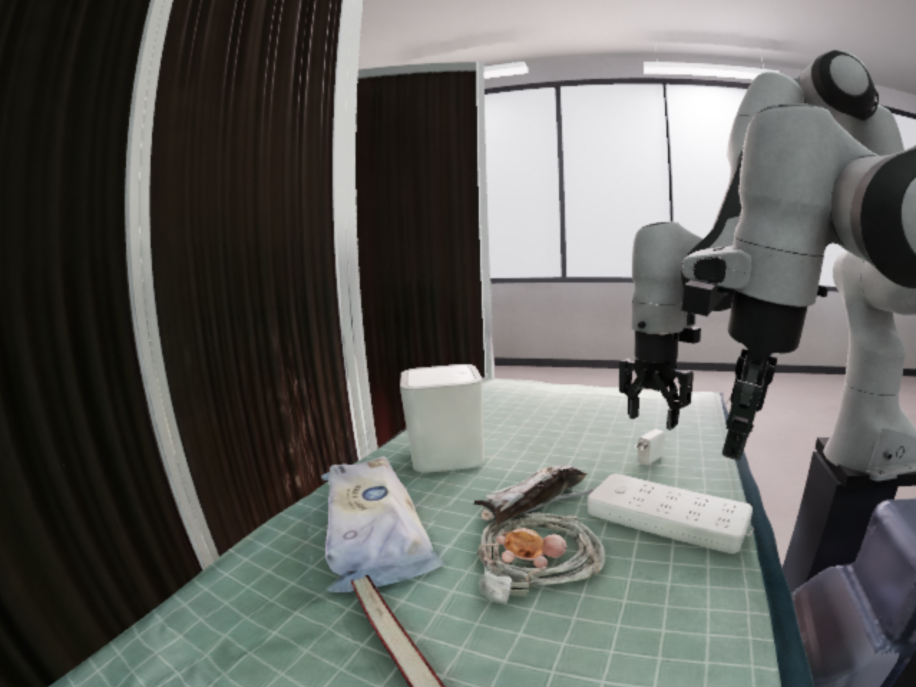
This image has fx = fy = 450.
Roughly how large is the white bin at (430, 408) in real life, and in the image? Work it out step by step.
Real size ≈ 19.7 cm
Edges: (439, 365), (451, 470)
Size in pixels = √((451 - 439)² + (470 - 365)²) = 106 px
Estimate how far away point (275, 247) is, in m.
0.672
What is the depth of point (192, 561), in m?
0.479
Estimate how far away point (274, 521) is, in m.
0.584
